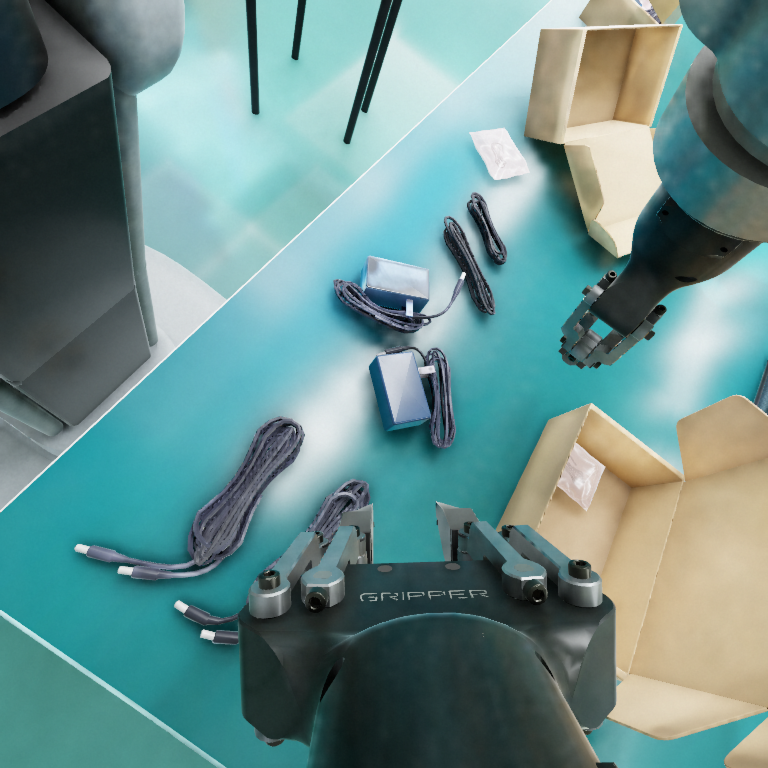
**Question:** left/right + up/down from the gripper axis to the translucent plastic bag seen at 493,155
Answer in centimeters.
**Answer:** right 10.9 / up 29.5

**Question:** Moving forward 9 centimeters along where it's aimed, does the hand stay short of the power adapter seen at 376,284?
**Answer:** yes

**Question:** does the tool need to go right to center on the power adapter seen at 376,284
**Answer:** no

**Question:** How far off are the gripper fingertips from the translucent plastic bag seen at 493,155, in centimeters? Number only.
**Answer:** 41.1

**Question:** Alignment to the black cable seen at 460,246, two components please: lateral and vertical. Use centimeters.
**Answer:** right 6.4 / up 18.4

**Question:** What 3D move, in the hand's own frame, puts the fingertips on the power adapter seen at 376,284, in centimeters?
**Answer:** left 1.5 / up 13.8 / forward 15.1

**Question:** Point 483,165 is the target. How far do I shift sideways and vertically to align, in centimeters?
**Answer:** right 10.2 / up 29.2

